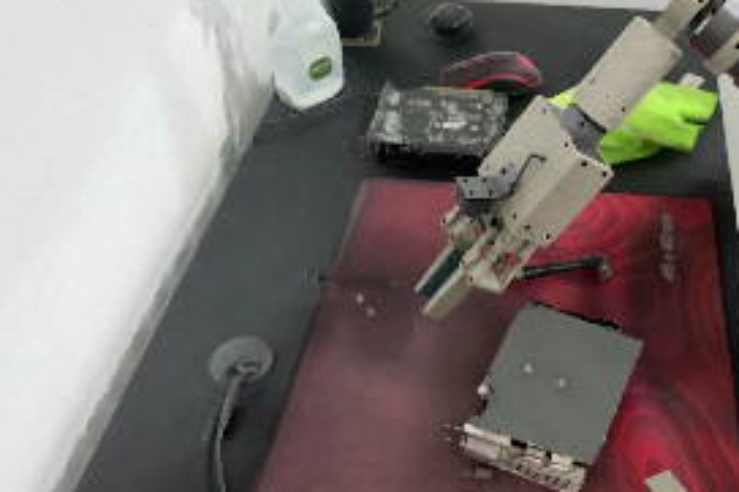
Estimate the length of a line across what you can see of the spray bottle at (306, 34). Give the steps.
Physical size ≈ 8.1 cm
Endpoints: (272, 38), (339, 32)
Apparent size = √((339 - 272)² + (38 - 32)²) = 67 px
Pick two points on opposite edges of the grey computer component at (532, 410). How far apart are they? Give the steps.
Physical size ≈ 15.4 cm
Endpoints: (509, 470), (571, 315)
Apparent size = √((571 - 509)² + (470 - 315)²) = 167 px
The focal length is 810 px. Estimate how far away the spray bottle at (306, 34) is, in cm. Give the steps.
Distance from the camera = focal length × physical size / apparent size = 810 × 8.1 / 67 = 97.9 cm
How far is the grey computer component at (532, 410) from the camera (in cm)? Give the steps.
Distance from the camera = focal length × physical size / apparent size = 810 × 15.4 / 167 = 74.7 cm
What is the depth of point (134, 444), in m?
0.704
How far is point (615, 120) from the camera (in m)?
0.594
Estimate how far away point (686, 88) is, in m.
1.028
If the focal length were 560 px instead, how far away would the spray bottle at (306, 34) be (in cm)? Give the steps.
Distance from the camera = focal length × physical size / apparent size = 560 × 8.1 / 67 = 67.7 cm
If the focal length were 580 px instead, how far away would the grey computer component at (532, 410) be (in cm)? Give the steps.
Distance from the camera = focal length × physical size / apparent size = 580 × 15.4 / 167 = 53.5 cm
